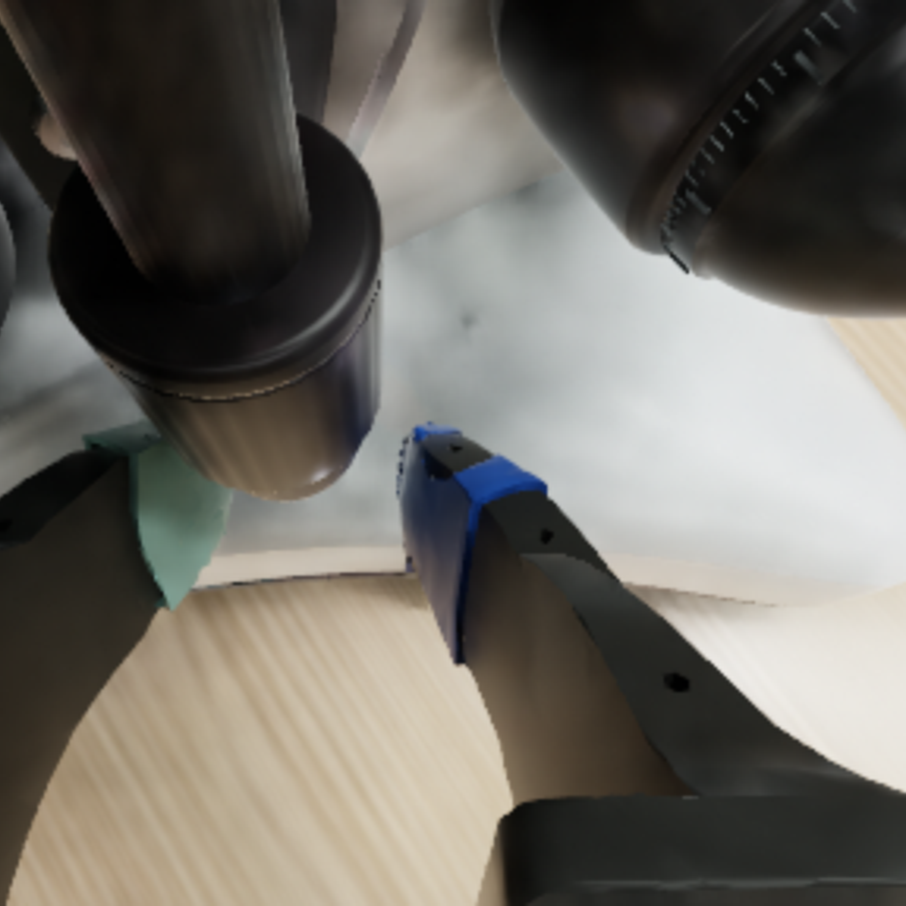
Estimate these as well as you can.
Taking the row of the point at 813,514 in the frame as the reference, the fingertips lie above it.
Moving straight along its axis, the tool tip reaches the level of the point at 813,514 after 6 millimeters.
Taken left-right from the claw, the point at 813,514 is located 93 millimeters to the right.
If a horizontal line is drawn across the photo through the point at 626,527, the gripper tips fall above it.
